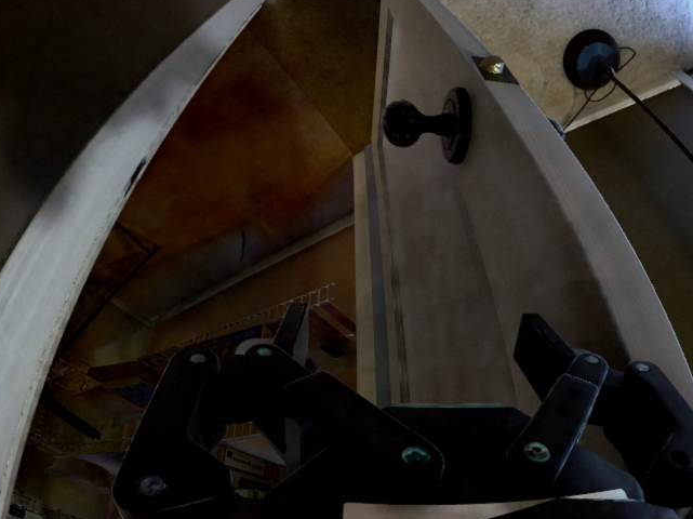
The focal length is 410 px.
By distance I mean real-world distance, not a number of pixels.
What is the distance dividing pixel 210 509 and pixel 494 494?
5.4 cm

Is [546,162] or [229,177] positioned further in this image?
[229,177]

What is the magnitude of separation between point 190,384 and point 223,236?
1642 millimetres

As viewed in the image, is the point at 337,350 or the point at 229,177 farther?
the point at 229,177

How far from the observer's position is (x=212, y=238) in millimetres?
1667

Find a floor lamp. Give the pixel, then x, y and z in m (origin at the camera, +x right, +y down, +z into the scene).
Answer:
(595, 57), at (0.785, -0.645, 1.022)

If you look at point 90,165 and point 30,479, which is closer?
point 90,165

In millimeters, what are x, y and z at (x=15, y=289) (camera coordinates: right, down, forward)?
(-228, 18, 217)

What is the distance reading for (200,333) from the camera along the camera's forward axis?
174.6 centimetres

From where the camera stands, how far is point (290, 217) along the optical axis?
159.8 centimetres

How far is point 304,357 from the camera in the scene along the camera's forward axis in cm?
14.6

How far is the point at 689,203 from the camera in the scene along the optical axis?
811 millimetres

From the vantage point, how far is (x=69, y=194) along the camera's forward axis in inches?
11.12

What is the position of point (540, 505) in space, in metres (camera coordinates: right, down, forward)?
(0.022, 0.027, 0.036)

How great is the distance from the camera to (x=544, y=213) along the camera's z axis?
7.62 inches

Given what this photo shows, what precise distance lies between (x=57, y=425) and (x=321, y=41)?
185.1 cm

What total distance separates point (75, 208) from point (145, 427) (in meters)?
0.288

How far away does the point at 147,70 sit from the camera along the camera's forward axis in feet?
1.434
